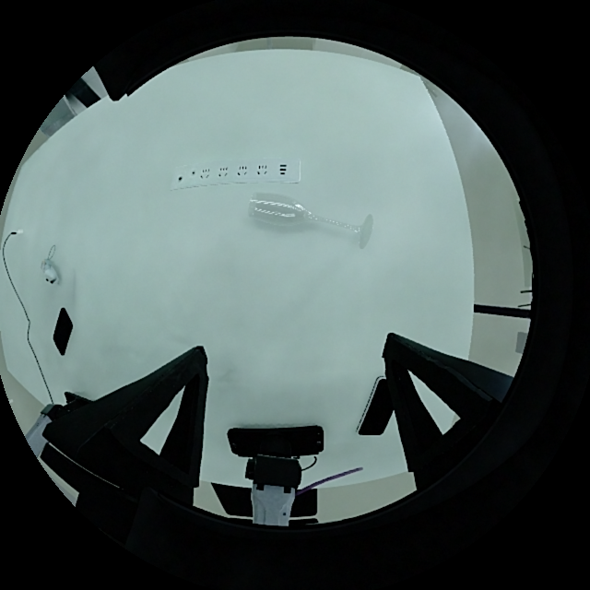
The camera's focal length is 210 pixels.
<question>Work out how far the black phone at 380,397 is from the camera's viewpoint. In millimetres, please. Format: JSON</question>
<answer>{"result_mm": 391}</answer>
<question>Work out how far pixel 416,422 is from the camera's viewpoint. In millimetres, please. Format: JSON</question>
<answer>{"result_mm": 69}</answer>
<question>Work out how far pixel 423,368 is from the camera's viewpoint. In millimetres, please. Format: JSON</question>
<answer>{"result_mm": 62}</answer>
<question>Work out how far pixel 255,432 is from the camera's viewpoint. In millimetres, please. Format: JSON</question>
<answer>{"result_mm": 357}</answer>
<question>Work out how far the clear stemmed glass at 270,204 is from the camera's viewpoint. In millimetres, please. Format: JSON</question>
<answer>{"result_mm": 328}</answer>
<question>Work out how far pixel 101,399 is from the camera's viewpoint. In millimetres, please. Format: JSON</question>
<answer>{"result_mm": 39}</answer>
